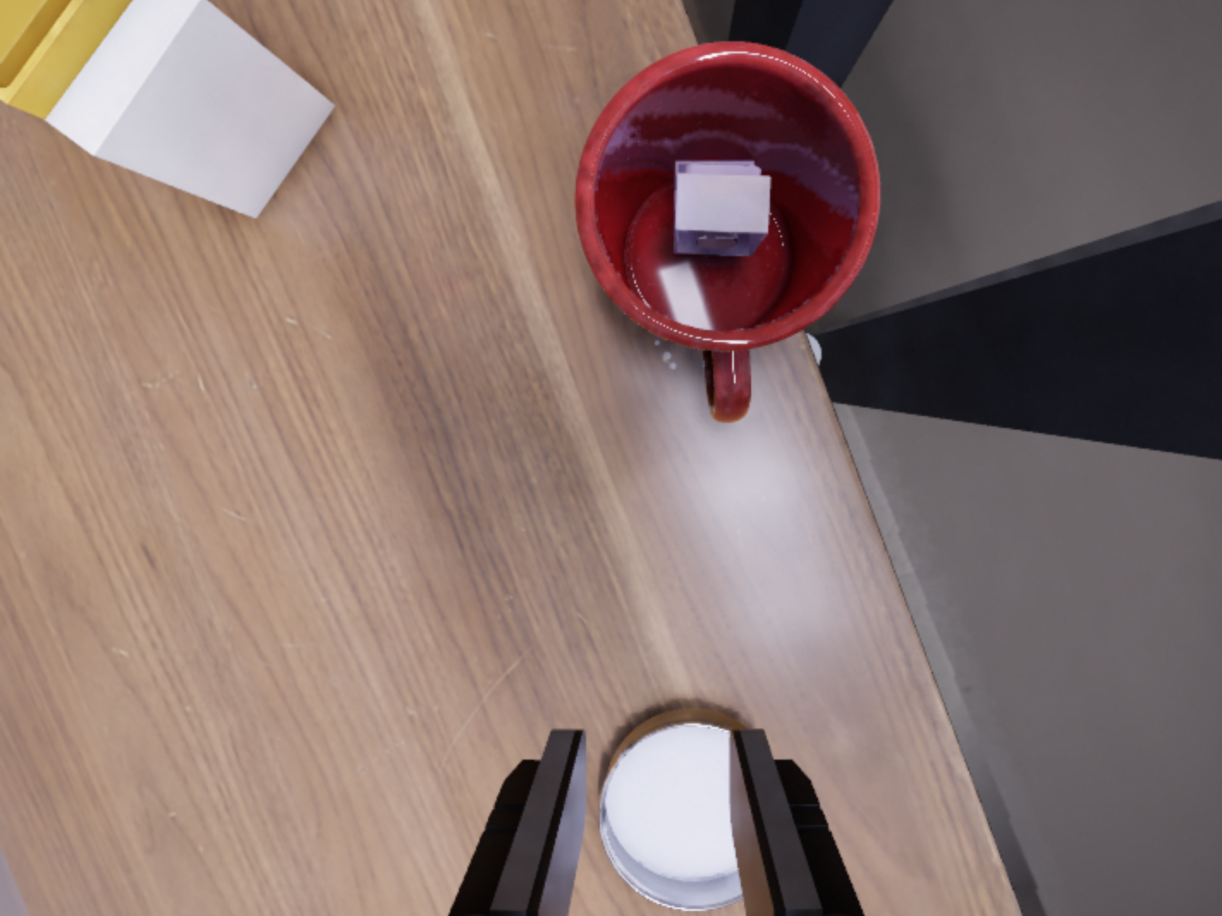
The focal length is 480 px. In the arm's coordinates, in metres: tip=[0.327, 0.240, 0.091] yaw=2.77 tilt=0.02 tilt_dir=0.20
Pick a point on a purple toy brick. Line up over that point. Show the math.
Purple toy brick: pixel (729, 222)
Going straight down, the gripper lands at: (662, 552)
Gap right in the image ≈ 0.024 m
Gap up in the image ≈ 0.136 m
Image right, in the arm's axes = (cos(yaw), sin(yaw)) = (cos(2.77), sin(2.77)) = (-0.932, 0.363)
Image up, in the arm's axes = (-sin(yaw), cos(yaw)) = (-0.363, -0.932)
Move = gap right · image right + gap up · image up = 0.024 · (-0.932, 0.363) + 0.136 · (-0.363, -0.932) = (-0.072, -0.118) m
Goal = tip + move = (0.327, 0.240) + (-0.072, -0.118) = (0.255, 0.122) m
Distance to move = √((-0.072)² + (-0.118)²) = 0.138 m
Already lined up (within 0.02 m)? 0.138 ≥ 0.02, so no
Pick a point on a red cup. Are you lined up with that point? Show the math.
Red cup: pixel (703, 299)
Going straight down, the gripper lands at: (662, 552)
Gap right in the image ≈ 0.019 m
Gap up in the image ≈ 0.119 m
Image right, in the arm's axes = (cos(yaw), sin(yaw)) = (cos(2.77), sin(2.77)) = (-0.932, 0.363)
Image up, in the arm's axes = (-sin(yaw), cos(yaw)) = (-0.363, -0.932)
Move = gap right · image right + gap up · image up = 0.019 · (-0.932, 0.363) + 0.119 · (-0.363, -0.932) = (-0.061, -0.104) m
Goal = tip + move = (0.327, 0.240) + (-0.061, -0.104) = (0.266, 0.136) m
Distance to move = √((-0.061)² + (-0.104)²) = 0.121 m
Lined up (within 0.02 m)? 0.121 ≥ 0.02, so no
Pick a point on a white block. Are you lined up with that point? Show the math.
White block: pixel (213, 93)
Going straight down, the gripper lands at: (662, 552)
Gap right in the image ≈ -0.167 m
Gap up in the image ≈ 0.190 m
Image right, in the arm's axes = (cos(yaw), sin(yaw)) = (cos(2.77), sin(2.77)) = (-0.932, 0.363)
Image up, in the arm's axes = (-sin(yaw), cos(yaw)) = (-0.363, -0.932)
Move = gap right · image right + gap up · image up = -0.167 · (-0.932, 0.363) + 0.190 · (-0.363, -0.932) = (0.087, -0.238) m
Goal = tip + move = (0.327, 0.240) + (0.087, -0.238) = (0.414, 0.002) m
Distance to move = √(0.087² + (-0.238)²) = 0.253 m
Lined up (within 0.02 m)? 0.253 ≥ 0.02, so no
